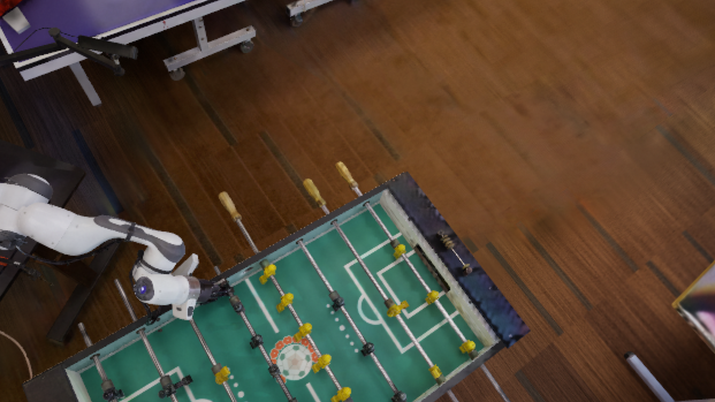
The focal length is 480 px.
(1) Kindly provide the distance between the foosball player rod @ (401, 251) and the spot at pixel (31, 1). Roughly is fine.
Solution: 198 cm
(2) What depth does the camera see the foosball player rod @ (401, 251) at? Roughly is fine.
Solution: 178 cm
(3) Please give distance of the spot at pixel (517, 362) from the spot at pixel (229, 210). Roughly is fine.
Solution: 169 cm
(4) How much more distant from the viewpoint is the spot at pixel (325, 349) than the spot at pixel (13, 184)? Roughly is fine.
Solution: 37 cm
